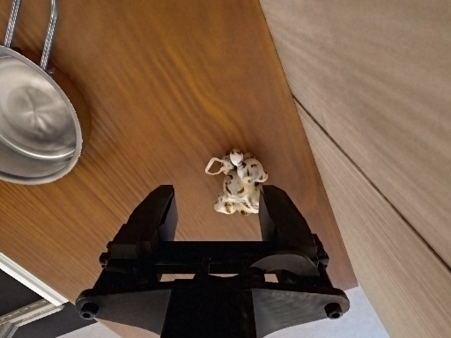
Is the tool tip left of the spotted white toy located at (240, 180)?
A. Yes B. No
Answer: A
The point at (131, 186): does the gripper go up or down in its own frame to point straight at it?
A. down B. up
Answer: A
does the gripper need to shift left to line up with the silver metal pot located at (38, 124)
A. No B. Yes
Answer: B
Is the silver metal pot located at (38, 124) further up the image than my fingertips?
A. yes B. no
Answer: A
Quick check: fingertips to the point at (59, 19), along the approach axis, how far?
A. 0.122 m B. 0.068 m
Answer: B
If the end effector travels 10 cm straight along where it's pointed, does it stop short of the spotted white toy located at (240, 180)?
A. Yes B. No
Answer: B
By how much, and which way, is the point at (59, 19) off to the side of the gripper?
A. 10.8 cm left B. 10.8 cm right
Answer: A
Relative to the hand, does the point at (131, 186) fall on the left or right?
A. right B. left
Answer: B
